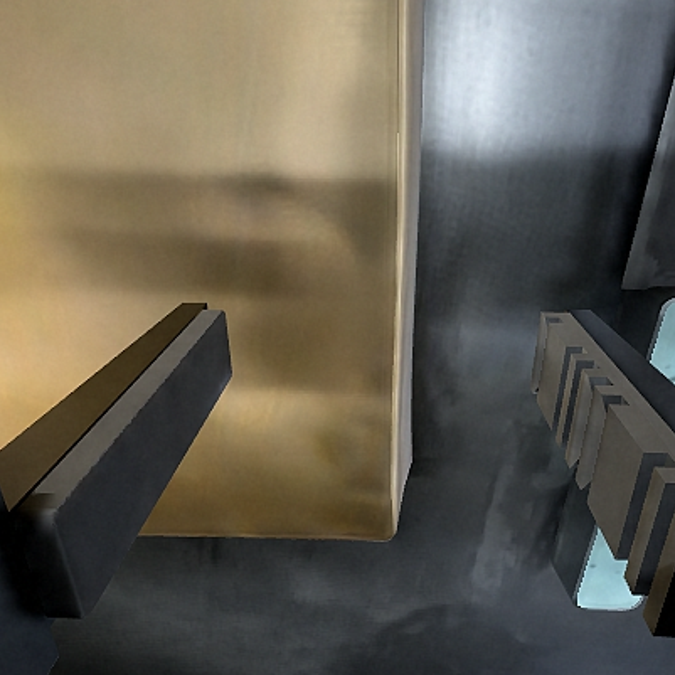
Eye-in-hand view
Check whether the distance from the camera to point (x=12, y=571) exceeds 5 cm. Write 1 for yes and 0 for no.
0

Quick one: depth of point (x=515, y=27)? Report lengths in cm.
13 cm

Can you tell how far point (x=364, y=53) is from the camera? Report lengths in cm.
9 cm

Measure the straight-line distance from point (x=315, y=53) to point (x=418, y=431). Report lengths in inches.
5 in

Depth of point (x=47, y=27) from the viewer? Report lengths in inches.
4 in

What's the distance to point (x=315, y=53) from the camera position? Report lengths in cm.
9 cm

